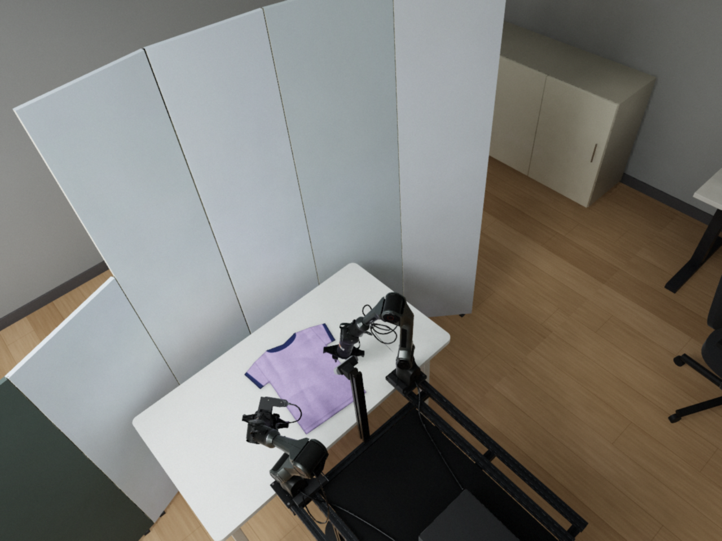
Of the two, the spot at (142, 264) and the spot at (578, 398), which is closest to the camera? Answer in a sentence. Comparing how far the spot at (142, 264) and the spot at (578, 398) are from the camera, the nearer is the spot at (142, 264).
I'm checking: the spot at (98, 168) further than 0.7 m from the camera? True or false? true
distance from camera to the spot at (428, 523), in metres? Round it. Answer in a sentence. In this image, the depth of the spot at (428, 523) is roughly 1.9 m.
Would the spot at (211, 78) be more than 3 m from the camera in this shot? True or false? false
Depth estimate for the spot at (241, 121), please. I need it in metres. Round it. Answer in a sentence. Looking through the camera, the spot at (241, 121) is about 2.0 m away.
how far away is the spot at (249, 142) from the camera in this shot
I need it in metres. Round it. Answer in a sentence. The camera depth at the spot at (249, 142) is 2.1 m.
